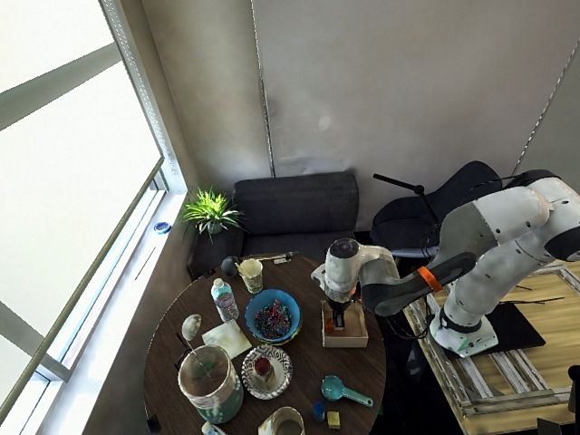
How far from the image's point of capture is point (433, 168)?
7.243 feet

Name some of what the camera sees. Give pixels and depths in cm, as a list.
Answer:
- potted plant (217,214): 186.5 cm
- blue measuring spoon (333,384): 84.4 cm
- plastic water bottle (227,315): 97.8 cm
- blue bowl (289,303): 98.1 cm

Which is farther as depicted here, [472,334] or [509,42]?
[509,42]

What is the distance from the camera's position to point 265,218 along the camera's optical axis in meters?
2.167

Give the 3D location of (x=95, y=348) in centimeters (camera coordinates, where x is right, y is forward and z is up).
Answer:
(-80.8, 117.5, -54.3)

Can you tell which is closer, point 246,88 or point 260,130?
point 246,88

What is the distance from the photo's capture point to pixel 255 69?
1745mm

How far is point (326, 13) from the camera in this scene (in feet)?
5.153

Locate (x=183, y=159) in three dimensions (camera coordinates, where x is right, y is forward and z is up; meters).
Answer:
(-0.730, 1.965, 0.399)

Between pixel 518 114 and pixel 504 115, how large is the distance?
8.8cm

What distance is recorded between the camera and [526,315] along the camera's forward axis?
4.090ft

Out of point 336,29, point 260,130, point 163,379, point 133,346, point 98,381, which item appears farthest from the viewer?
point 260,130

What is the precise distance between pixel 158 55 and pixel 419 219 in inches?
84.36

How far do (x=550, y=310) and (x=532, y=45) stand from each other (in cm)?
143.5

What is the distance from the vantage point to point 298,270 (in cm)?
117.5

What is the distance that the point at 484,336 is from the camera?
1077 mm

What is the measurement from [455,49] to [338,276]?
1664 mm

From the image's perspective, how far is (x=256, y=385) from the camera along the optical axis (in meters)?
0.851
